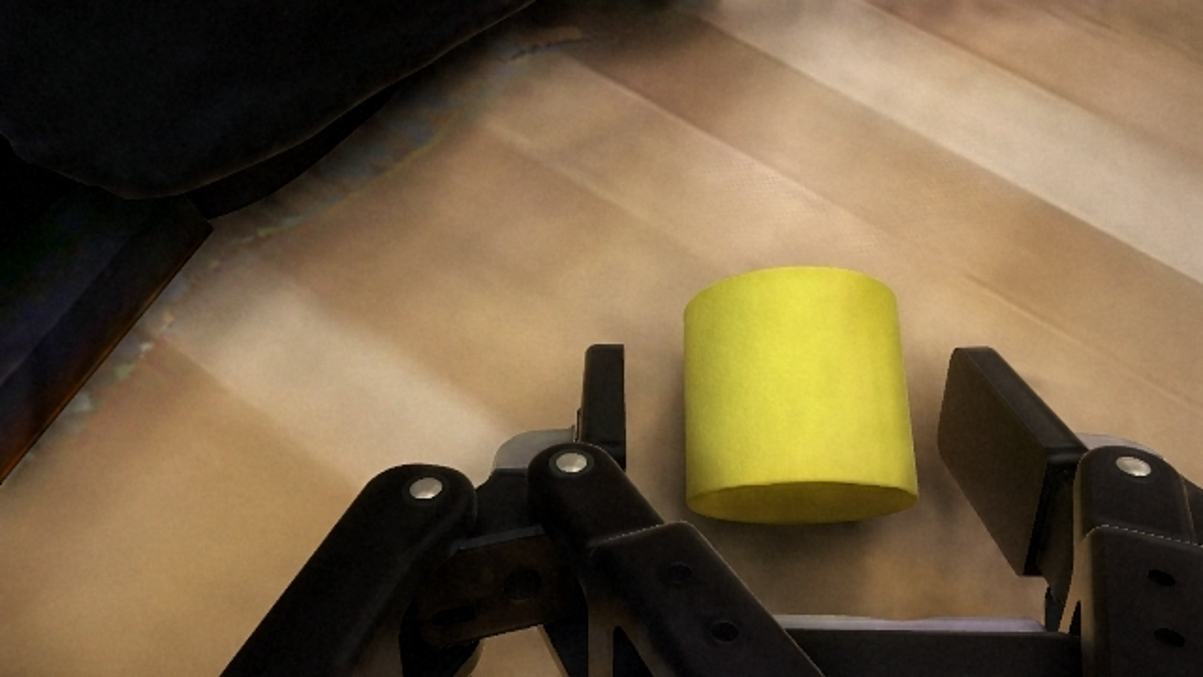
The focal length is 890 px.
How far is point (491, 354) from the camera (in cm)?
18.1
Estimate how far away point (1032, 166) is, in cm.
19.5
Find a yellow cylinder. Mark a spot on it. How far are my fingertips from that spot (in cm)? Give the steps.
Where the fingertips would meet: pixel (780, 381), depth ≈ 16.5 cm
Yellow cylinder: pixel (775, 335), depth ≈ 14.1 cm
Forward = object depth - fingertip depth = 14.1 - 16.5 = -2.4 cm
Right of the fingertips ≈ -0.6 cm
Down from the fingertips ≈ -0.9 cm
Total distance = sqrt(forward^2 + right^2 + down^2) = sqrt((-2.4)^2 + (-0.6)^2 + (-0.9)^2) = 2.6 cm
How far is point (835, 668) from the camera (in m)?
0.09
